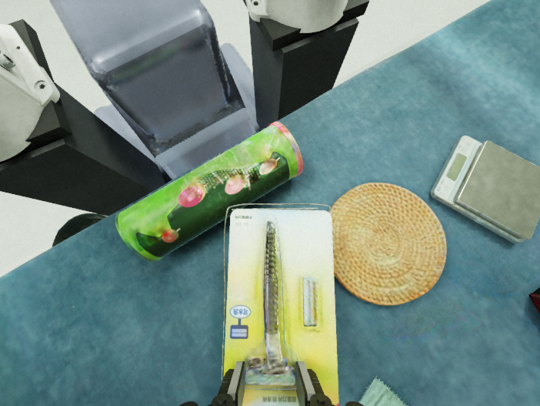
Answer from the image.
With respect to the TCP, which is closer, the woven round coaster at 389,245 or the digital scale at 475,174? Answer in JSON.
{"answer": "woven round coaster"}

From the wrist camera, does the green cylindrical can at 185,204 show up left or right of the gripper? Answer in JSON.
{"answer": "left"}

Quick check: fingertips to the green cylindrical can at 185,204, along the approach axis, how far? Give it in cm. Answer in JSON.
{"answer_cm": 2.9}

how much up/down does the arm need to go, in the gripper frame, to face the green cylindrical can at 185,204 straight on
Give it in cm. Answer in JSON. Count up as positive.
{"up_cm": 14.3}

